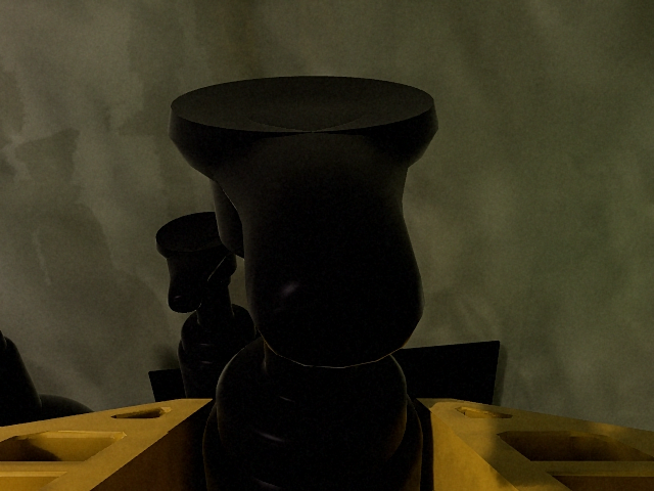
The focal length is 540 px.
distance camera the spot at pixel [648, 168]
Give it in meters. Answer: Depth: 0.213 m.
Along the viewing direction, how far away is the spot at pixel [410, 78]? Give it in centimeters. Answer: Its depth is about 18.9 cm.
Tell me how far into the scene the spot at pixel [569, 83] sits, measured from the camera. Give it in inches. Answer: I'd say 7.7 in.
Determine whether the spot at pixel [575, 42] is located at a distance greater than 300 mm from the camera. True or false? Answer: false
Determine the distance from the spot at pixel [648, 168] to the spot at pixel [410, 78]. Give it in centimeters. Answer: Estimated: 10.4 cm.
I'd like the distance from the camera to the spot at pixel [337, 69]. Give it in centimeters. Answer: Close to 18.5 cm.
